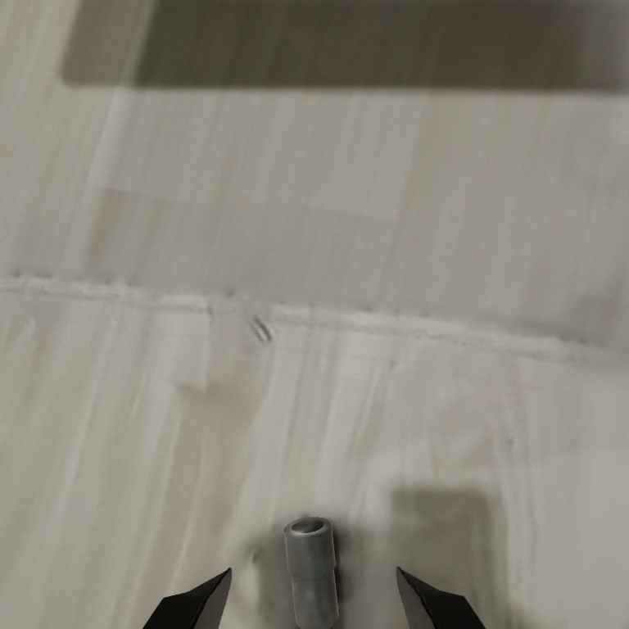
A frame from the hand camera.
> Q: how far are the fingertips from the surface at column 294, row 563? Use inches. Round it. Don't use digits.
two inches
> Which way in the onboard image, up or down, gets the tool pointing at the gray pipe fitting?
down
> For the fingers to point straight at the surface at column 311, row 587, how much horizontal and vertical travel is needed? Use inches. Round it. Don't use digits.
left by zero inches, then down by one inch
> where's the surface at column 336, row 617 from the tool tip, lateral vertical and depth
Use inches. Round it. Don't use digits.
right by zero inches, then down by two inches, then forward by two inches
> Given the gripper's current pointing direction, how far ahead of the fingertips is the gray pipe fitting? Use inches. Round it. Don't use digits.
two inches
